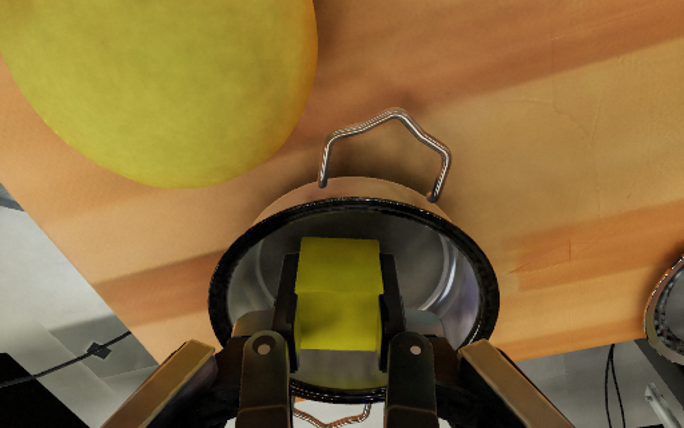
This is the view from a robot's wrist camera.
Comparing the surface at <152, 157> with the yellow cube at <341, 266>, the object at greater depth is the yellow cube at <341, 266>.
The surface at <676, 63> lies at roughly 0.13 m from the camera.
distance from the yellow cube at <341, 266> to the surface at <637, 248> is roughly 0.12 m
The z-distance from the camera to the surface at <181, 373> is 0.11 m.
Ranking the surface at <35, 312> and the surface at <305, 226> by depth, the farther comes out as the surface at <35, 312>.
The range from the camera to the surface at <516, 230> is 0.16 m.
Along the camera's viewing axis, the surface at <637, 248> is 0.17 m out.
